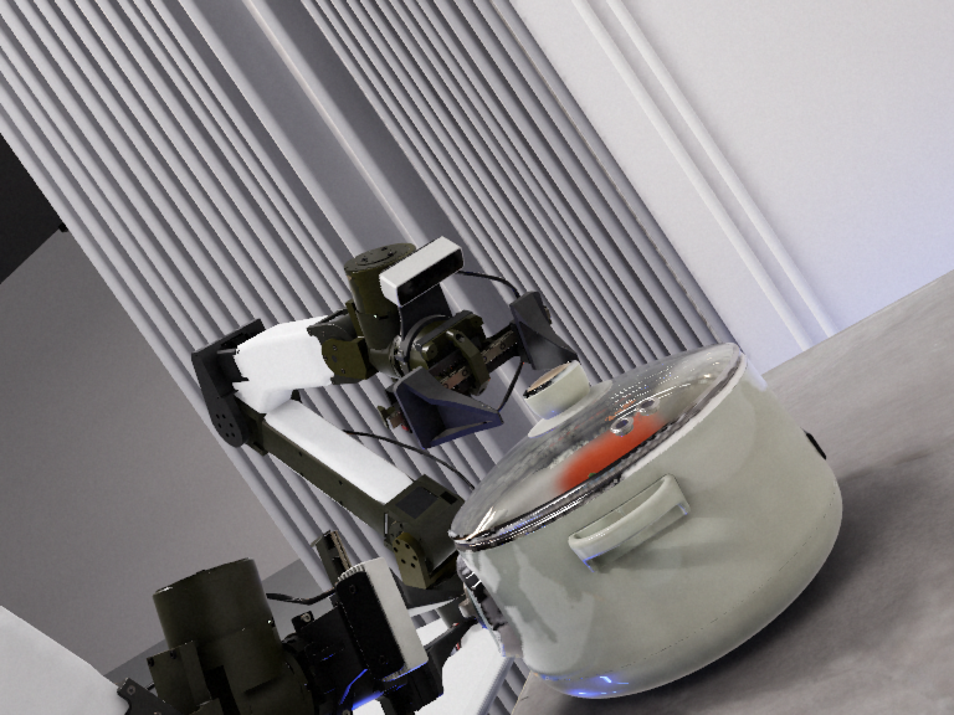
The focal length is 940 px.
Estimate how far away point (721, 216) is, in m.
1.714
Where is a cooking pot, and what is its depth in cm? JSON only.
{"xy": [716, 487], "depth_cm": 54.2}
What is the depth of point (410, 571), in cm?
91.3
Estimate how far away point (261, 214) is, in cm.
203.6
